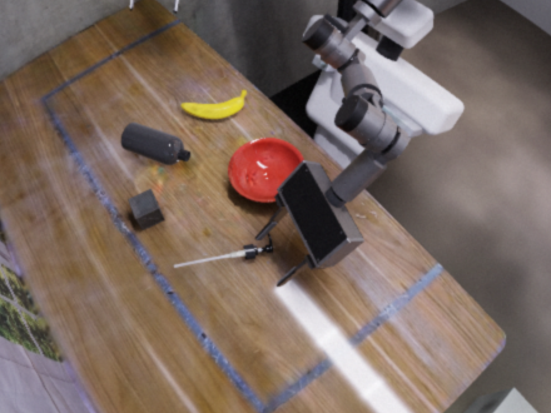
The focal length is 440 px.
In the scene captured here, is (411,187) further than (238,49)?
Yes

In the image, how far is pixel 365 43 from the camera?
1181 millimetres

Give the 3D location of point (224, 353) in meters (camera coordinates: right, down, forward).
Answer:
(-0.097, 0.274, 0.780)

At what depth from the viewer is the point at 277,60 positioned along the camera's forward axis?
2054mm

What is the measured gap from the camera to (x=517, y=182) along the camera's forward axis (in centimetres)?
197.1

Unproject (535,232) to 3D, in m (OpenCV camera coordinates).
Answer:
(1.242, 0.115, 1.831)

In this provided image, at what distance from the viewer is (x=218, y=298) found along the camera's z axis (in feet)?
2.738

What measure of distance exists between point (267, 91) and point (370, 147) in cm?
167.9

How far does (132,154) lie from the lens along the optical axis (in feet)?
3.326

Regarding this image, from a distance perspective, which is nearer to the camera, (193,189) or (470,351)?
(470,351)

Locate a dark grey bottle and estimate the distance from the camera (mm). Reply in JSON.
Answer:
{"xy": [170, 153], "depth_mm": 941}

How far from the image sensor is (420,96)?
3.545 feet

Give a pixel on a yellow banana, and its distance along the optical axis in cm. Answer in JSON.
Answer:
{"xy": [202, 112], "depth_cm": 103.2}

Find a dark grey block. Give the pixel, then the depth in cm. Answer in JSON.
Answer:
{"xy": [147, 214], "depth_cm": 87.2}

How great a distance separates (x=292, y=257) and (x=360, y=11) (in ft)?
1.630

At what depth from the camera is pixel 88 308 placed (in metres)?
0.827

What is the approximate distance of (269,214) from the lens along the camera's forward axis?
3.029ft

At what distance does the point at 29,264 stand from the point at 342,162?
96.4 centimetres

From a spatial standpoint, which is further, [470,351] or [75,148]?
[75,148]

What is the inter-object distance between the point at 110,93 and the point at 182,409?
2.752 feet
